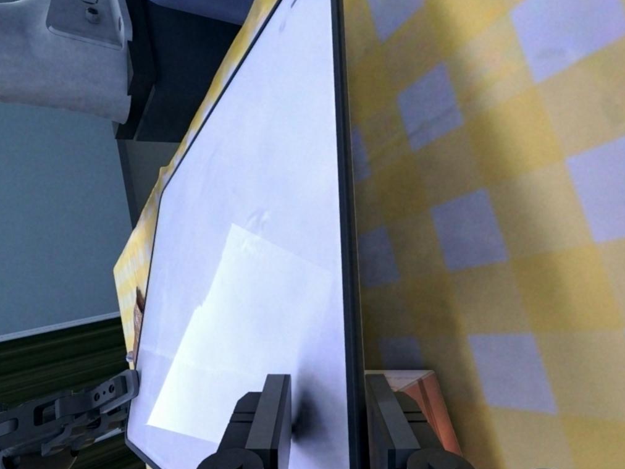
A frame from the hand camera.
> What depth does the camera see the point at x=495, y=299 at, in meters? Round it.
It's about 0.15 m away.
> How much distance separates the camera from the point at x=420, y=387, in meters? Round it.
0.16 m, roughly.
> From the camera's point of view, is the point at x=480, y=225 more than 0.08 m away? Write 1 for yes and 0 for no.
1
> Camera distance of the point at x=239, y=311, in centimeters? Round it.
I'd estimate 16 cm.
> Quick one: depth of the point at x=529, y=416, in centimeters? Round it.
14 cm.
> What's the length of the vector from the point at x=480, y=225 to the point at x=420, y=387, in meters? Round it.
Best guess: 0.07 m.
